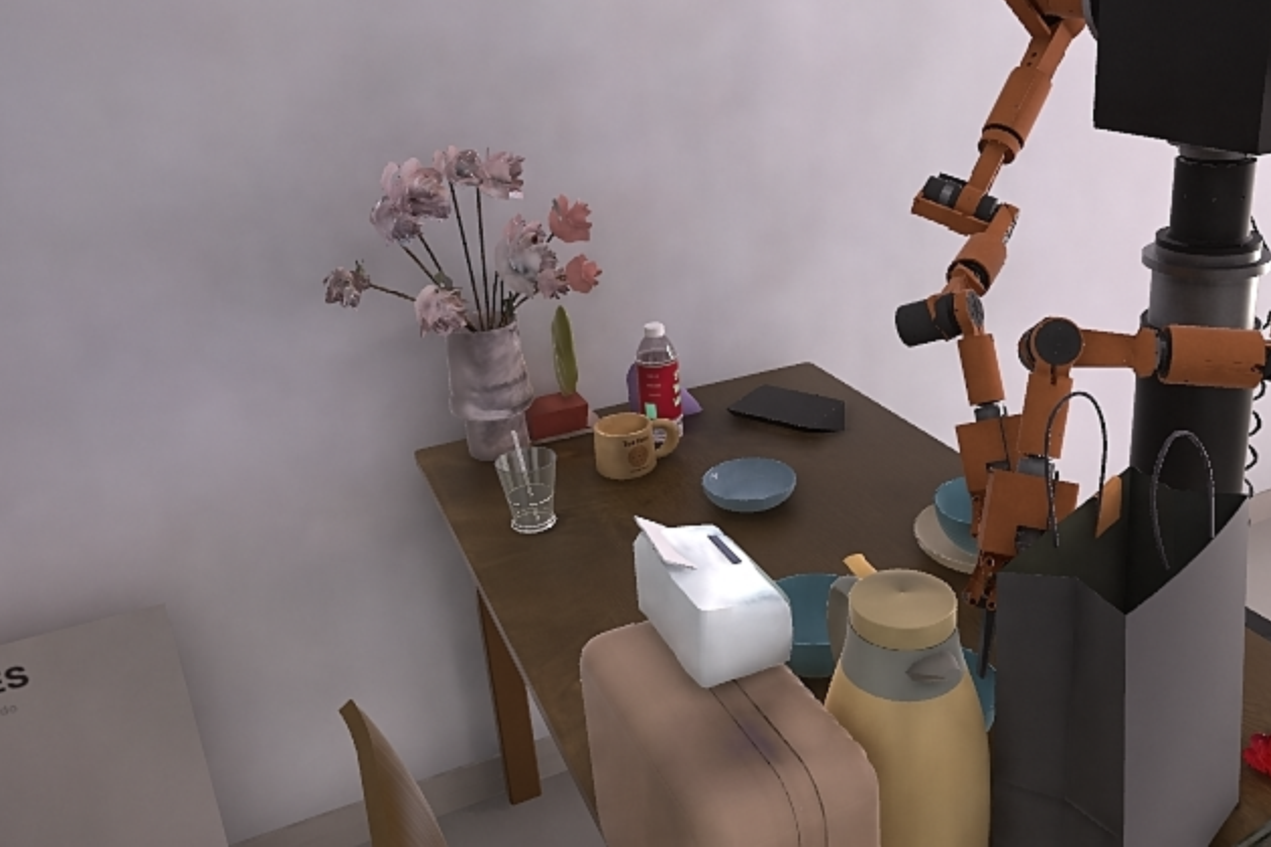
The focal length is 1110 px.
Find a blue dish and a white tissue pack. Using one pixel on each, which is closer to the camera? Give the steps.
Blue dish: at (738, 492), depth ≈ 164.6 cm
White tissue pack: at (714, 599), depth ≈ 84.9 cm
Depths: 84.9 < 164.6
Answer: white tissue pack
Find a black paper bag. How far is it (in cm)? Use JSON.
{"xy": [1084, 607], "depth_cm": 81.0}
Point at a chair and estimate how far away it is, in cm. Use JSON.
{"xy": [386, 813], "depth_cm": 83.9}
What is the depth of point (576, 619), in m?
1.36
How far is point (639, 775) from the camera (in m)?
0.84
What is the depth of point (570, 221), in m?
1.69
